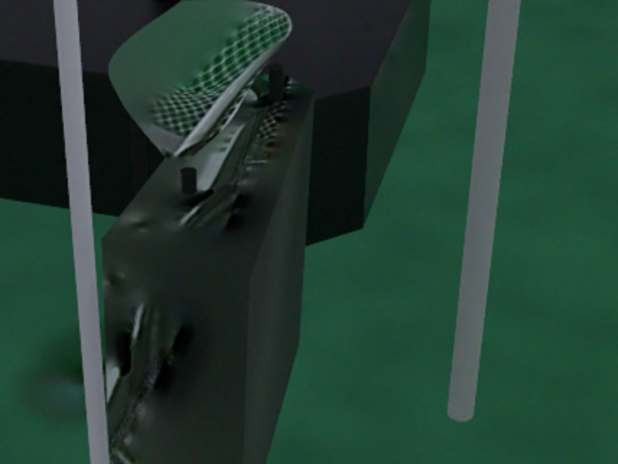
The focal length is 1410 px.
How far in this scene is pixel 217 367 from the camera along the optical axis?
1274 millimetres

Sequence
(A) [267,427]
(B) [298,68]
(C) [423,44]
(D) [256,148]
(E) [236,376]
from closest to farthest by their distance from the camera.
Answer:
(E) [236,376]
(D) [256,148]
(A) [267,427]
(B) [298,68]
(C) [423,44]

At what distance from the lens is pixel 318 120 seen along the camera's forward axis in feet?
5.642

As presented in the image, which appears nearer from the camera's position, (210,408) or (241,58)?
(210,408)

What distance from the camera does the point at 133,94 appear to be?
4.410 ft

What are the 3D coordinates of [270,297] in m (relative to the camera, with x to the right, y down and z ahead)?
(-0.037, 0.063, 1.363)

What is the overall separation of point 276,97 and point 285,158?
0.115 meters

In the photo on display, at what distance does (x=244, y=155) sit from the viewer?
138.0 cm

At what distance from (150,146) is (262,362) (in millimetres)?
509

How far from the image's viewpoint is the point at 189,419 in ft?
4.335

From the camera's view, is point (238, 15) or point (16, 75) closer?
point (238, 15)

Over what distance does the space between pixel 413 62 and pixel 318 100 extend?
0.422 m

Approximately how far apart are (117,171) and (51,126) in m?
0.102

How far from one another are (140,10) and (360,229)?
42.2 cm

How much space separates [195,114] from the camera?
1.342 meters

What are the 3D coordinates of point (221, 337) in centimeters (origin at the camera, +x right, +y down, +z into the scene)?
(-7.8, 9.4, 125.4)

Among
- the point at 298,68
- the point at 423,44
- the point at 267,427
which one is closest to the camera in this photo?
the point at 267,427

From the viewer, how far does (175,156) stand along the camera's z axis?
127.6 centimetres

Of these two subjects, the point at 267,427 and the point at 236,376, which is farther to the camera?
the point at 267,427

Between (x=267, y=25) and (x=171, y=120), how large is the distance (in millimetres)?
200

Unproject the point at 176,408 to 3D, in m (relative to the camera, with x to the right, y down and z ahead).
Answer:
(-0.124, 0.165, 1.320)

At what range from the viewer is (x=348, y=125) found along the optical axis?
174.9 centimetres

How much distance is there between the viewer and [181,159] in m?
1.274
